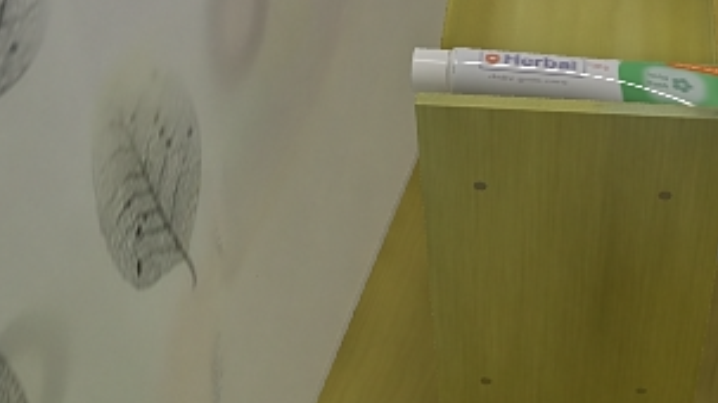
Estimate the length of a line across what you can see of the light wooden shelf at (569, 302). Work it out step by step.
Actual span ≈ 15.0 cm
Edge pixels: (431, 302), (710, 302)
Span in the image = 710 − 431 = 279 px
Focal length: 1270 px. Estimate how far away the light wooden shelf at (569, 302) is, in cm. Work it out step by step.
Depth = focal length × actual span / span in the image = 1270 × 15.0 / 279 = 68.3 cm
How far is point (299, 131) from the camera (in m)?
0.779
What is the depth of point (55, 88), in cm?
50.4
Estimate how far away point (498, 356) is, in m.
0.726
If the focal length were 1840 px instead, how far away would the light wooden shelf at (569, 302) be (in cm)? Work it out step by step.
Depth = focal length × actual span / span in the image = 1840 × 15.0 / 279 = 98.9 cm
